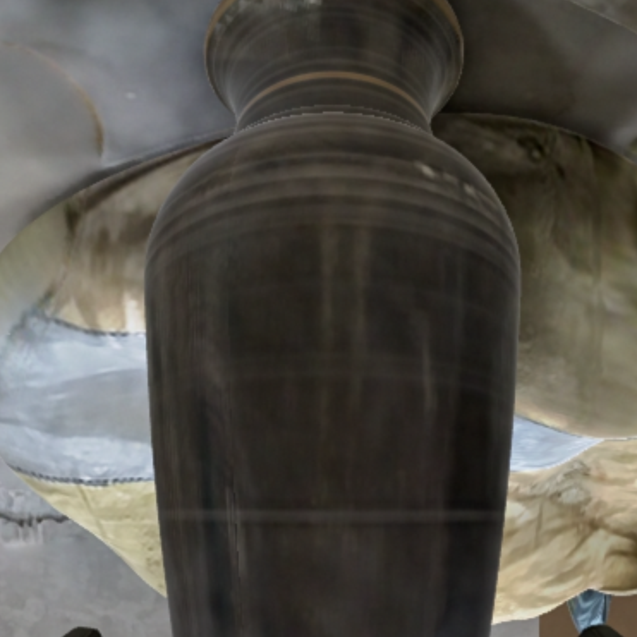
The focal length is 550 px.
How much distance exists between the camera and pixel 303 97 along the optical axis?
5.11 inches

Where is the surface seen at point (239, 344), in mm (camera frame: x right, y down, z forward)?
(-13, 4, 92)

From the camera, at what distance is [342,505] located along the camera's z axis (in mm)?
82

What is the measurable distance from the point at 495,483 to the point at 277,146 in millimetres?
76

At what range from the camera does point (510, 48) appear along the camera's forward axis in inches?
6.52

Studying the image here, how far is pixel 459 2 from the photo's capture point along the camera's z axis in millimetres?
150

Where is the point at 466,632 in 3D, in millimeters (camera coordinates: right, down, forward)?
(27, 56, 85)

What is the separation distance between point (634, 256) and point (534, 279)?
1.78 inches

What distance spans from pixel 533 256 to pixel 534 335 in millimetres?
30

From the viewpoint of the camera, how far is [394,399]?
0.288 ft

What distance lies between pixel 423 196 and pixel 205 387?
0.171 feet

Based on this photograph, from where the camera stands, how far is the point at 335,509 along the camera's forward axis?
82 millimetres

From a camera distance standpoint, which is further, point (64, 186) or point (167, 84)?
point (64, 186)

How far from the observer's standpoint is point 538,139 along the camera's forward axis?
19.1cm

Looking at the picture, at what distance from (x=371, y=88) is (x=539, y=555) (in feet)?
1.103

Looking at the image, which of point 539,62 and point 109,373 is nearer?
point 539,62

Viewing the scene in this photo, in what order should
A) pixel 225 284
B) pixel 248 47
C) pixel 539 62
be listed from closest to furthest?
pixel 225 284, pixel 248 47, pixel 539 62

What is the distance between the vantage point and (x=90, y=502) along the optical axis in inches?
10.85

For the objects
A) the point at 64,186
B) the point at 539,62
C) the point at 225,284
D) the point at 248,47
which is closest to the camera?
the point at 225,284

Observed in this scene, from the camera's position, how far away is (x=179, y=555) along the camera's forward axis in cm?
9.2

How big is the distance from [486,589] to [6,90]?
0.226 metres

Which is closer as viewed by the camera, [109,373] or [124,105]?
[124,105]

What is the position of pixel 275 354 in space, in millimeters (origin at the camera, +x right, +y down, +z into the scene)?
(-7, 6, 90)
